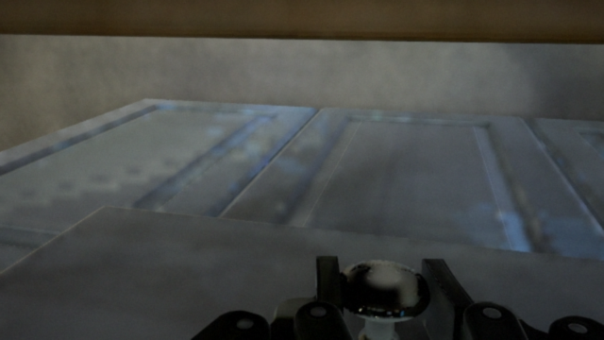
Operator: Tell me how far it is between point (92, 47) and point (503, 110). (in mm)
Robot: Point (92, 47) and point (503, 110) sit about 841 millimeters from each other.
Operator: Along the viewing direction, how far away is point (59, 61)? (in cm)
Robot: The camera sees point (59, 61) at a depth of 108.0 centimeters.
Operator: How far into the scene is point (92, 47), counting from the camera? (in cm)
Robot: The distance from the camera to point (92, 47) is 105.0 centimeters.
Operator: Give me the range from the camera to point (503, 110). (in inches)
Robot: Along the camera's viewing axis, point (503, 110) is 35.0 inches out.
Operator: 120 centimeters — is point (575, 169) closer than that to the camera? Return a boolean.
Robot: true
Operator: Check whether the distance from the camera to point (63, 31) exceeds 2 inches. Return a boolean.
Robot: true
